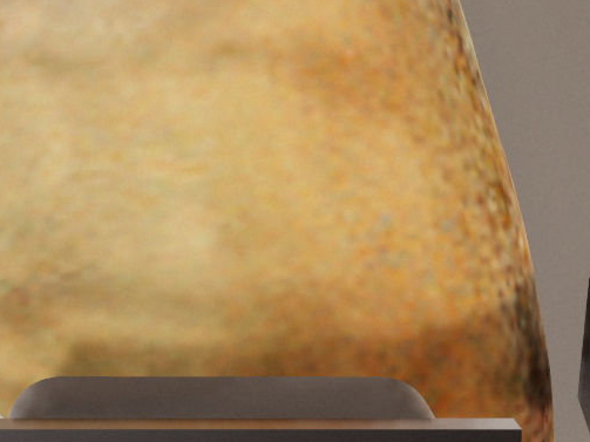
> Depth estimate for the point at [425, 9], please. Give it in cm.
Estimated at 17.0 centimetres.
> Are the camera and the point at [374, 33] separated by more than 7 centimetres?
yes
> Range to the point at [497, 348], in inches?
I'd estimate 6.7 inches.
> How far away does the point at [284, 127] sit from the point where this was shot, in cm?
The camera is 16.1 centimetres from the point at [284, 127].
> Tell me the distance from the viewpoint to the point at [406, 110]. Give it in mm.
I'd estimate 166 millimetres.
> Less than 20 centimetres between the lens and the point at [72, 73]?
yes
